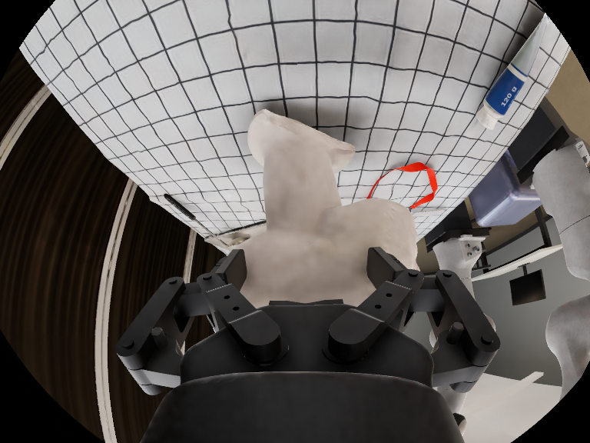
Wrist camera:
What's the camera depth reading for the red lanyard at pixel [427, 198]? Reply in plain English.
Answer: The distance from the camera to the red lanyard at pixel [427, 198] is 0.424 metres.
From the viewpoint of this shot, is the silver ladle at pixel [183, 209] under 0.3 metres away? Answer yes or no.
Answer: No.
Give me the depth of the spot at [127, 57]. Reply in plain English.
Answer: The spot at [127, 57] lies at roughly 0.150 metres from the camera.
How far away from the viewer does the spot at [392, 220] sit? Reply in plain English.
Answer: From the viewpoint of this photo, the spot at [392, 220] is 0.174 metres away.
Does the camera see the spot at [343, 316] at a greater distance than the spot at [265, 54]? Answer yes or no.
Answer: No.
